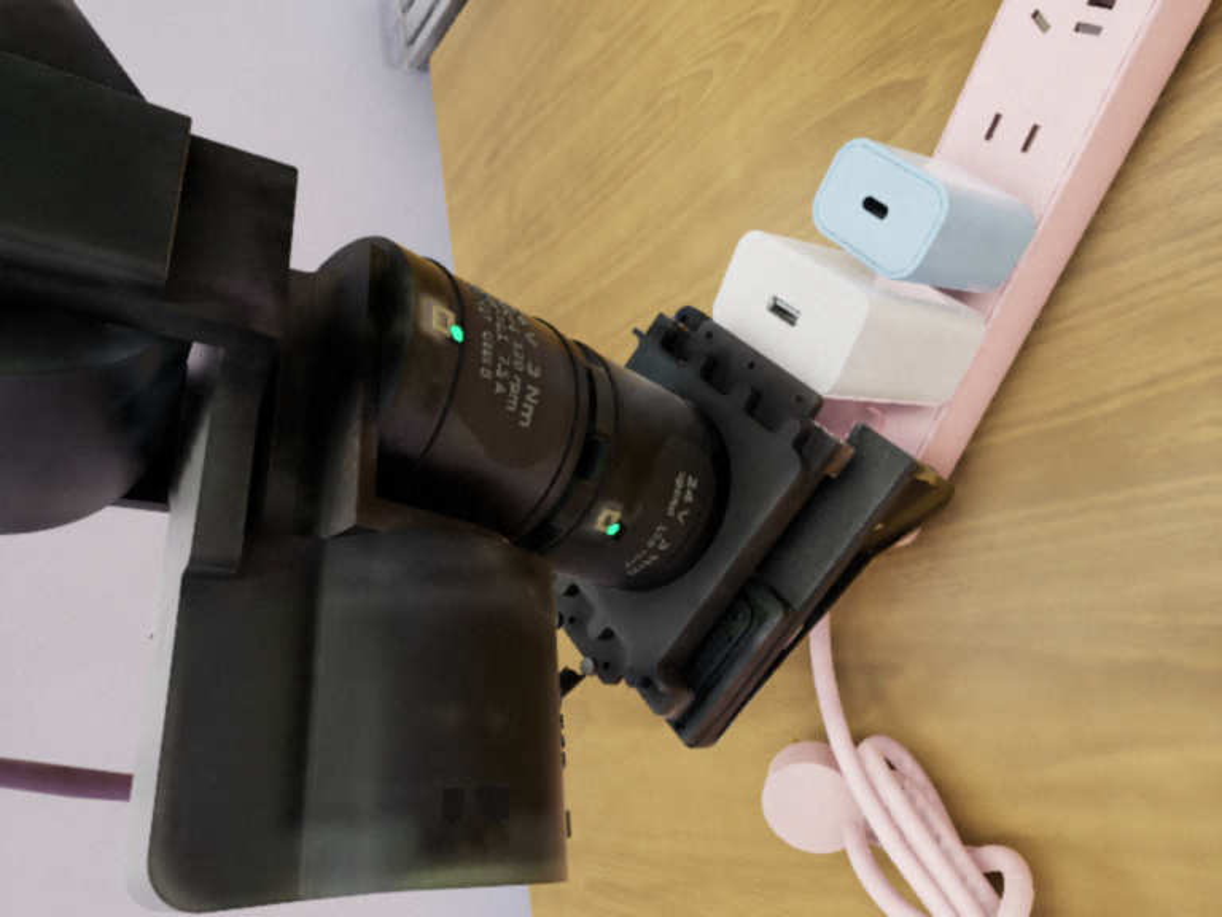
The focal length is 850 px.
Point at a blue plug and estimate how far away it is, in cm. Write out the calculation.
Pixel: (963, 230)
Edges: (826, 174), (1013, 268)
Span in the image = sqrt((1013 - 826)^2 + (268 - 174)^2) = 209 px
True span: about 5.9 cm
Depth = focal length * true span / span in the image = 850 * 5.9 / 209 = 24.0 cm
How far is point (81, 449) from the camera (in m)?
0.142
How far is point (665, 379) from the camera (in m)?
0.249
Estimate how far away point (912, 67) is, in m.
0.303
